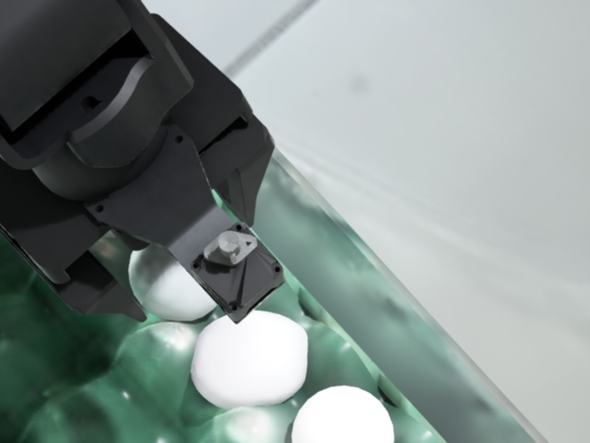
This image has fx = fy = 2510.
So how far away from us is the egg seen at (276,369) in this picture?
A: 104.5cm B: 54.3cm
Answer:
A
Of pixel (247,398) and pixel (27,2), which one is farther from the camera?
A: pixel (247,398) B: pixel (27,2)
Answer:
A
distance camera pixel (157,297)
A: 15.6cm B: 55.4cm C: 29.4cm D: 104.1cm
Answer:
D
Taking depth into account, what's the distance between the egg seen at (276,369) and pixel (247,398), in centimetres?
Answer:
1.7cm
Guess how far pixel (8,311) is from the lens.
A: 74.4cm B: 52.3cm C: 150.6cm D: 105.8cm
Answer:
D
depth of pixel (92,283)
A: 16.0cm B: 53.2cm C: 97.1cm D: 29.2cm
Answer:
C
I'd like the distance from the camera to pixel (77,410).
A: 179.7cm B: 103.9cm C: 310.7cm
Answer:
B
